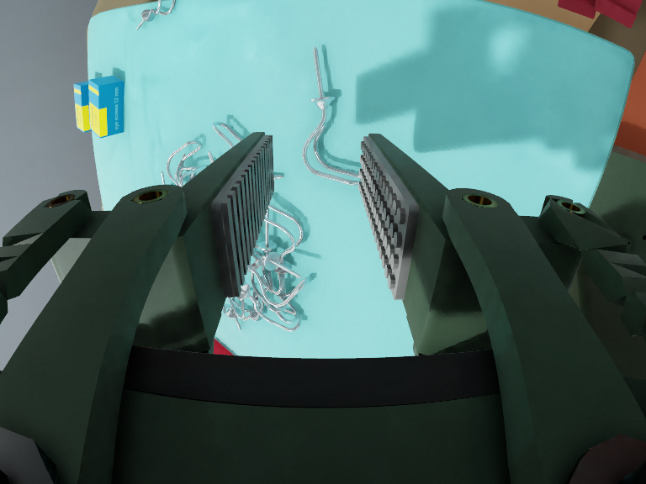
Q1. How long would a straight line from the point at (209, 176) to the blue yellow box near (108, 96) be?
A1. A string stretched from the point at (209, 176) to the blue yellow box near (108, 96) would measure 12.3 in.

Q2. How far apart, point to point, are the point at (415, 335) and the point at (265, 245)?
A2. distance from the point at (415, 335) to the point at (265, 245) is roughly 6.9 in

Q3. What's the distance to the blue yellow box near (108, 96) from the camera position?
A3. The distance between the lens and the blue yellow box near (108, 96) is 10.7 in.

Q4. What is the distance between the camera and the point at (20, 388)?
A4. The camera's distance to the point at (20, 388) comes out to 0.6 in.

